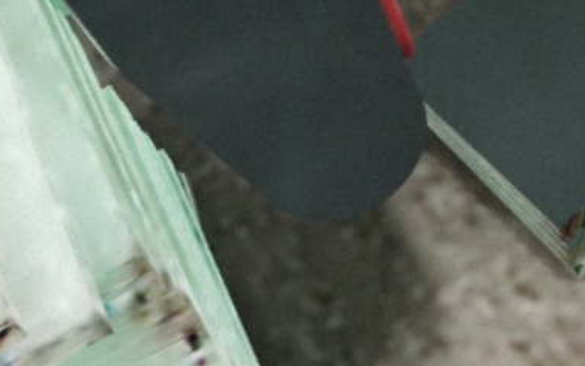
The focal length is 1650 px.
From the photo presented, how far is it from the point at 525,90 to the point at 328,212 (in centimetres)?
7.7

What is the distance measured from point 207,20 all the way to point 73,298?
1.72 inches

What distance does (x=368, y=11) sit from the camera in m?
0.215

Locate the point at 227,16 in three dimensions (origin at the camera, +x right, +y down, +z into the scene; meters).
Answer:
(-0.008, -0.021, 0.209)

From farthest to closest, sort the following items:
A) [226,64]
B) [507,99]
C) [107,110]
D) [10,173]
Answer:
[507,99] → [107,110] → [10,173] → [226,64]

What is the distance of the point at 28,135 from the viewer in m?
0.240

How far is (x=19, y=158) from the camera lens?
9.38 inches

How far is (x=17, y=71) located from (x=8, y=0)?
0.014 metres

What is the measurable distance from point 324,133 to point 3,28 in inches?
2.50

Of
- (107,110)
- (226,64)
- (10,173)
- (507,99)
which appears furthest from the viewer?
(507,99)

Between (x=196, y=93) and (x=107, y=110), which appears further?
(x=107, y=110)

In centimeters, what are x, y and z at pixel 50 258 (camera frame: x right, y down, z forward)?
(-3.4, 1.0, 22.8)

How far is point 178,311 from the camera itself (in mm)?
244

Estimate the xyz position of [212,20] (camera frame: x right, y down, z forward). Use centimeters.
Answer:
(-1.0, -2.1, 20.9)

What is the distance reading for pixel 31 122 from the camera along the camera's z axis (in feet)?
0.803

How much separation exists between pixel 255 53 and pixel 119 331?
0.052 m

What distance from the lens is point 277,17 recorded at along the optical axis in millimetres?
212

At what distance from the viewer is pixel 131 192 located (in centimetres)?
25.0

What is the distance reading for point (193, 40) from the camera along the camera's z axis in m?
0.210

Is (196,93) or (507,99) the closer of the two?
(196,93)

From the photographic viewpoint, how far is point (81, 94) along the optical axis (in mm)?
262

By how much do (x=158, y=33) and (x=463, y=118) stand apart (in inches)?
3.94
